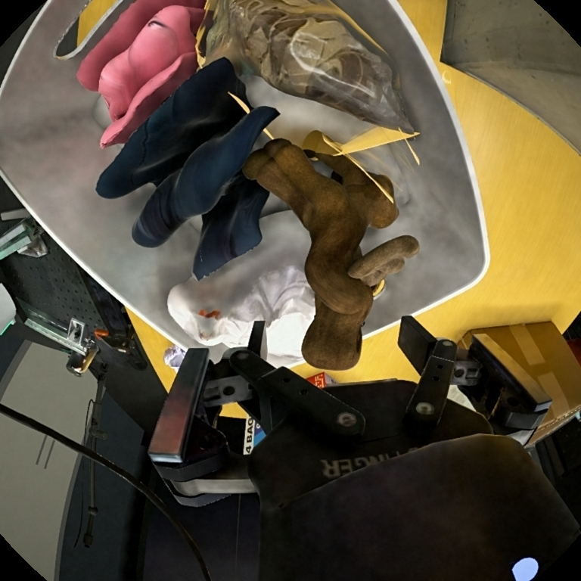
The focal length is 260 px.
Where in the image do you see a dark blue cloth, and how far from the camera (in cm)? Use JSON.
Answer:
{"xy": [187, 172], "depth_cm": 16.6}

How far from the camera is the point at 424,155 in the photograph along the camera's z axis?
181mm

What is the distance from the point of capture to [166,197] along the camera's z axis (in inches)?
7.26

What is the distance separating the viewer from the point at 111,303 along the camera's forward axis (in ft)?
1.397

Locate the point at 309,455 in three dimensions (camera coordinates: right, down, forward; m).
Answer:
(0.005, 0.046, 0.063)

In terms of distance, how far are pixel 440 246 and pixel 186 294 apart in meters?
0.253

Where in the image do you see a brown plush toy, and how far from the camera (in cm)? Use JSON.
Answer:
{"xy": [318, 197], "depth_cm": 18.9}

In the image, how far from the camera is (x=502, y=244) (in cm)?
33.8

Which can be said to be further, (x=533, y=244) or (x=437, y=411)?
(x=533, y=244)

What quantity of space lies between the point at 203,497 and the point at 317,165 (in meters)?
0.309

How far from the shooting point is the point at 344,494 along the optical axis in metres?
0.034

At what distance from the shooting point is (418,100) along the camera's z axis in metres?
0.126

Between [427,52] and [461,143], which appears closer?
[427,52]

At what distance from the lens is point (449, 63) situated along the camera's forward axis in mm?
188

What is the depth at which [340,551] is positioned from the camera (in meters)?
0.024

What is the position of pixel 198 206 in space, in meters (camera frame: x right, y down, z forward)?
(-0.070, -0.063, 0.183)

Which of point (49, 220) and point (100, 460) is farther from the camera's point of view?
point (49, 220)

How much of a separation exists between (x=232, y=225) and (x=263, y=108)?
4.23 inches

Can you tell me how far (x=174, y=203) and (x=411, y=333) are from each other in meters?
0.191
